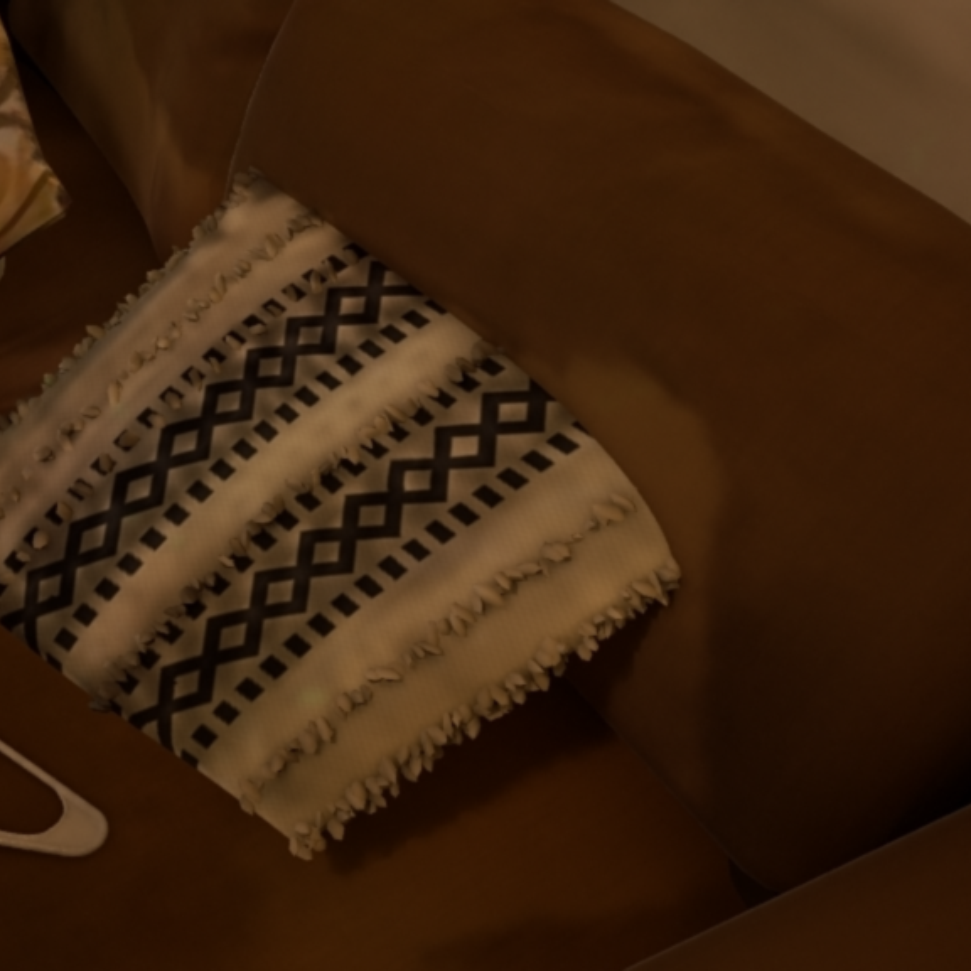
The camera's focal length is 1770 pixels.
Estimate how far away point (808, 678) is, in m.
1.19
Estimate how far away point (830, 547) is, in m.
1.15
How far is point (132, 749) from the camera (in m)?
1.39
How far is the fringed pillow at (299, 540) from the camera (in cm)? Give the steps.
True size ≈ 38.8 cm
Opposite edges: (126, 719), (491, 343)
Size in pixels = sqrt((491 - 126)^2 + (719 - 343)^2) = 524 px
Depth = focal length * true size / size in pixels = 1770 * 38.8 / 524 = 131.1 cm
